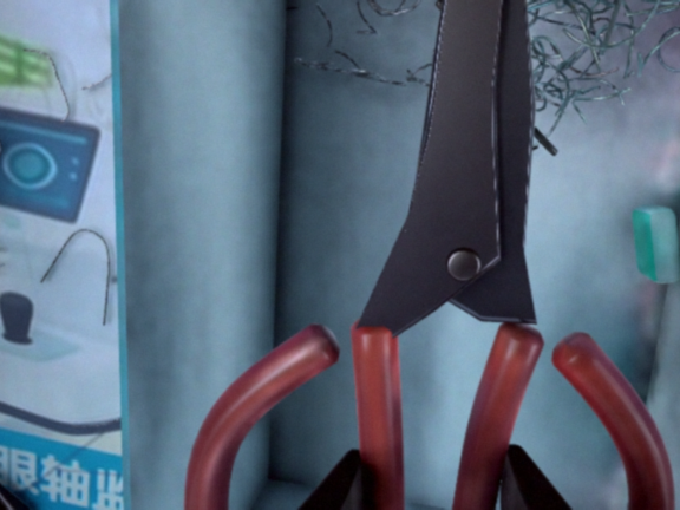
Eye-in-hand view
the green eraser at 656,228 left-right relation to gripper = right
sideways move to the point at 61,470 (mm; positive means right) = -181
Image vertical correction to aim the gripper at the green eraser at 656,228 = up
the green eraser at 656,228 forward separation from the fingertips along the tool axis (mm) = 91
